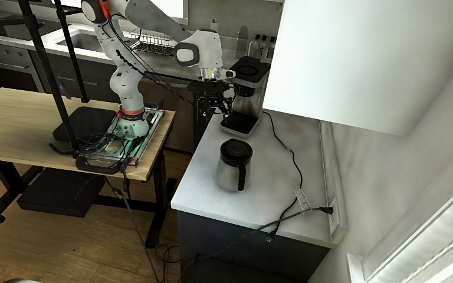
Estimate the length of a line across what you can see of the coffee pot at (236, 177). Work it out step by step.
Physical span ≈ 21.5 cm
Edges: (229, 190), (240, 140)
Apparent span = √((240 − 229)² + (190 − 140)²) = 51 px
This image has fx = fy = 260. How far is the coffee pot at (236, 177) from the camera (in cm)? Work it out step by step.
Distance from the camera = focal length × physical span ÷ apparent span = 260 × 21.5 ÷ 51 = 109.6 cm
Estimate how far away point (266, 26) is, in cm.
222.1
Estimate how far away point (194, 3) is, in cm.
223.4
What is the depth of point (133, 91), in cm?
122.2
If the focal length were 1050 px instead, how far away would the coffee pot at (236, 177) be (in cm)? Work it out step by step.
Distance from the camera = focal length × physical span ÷ apparent span = 1050 × 21.5 ÷ 51 = 442.6 cm
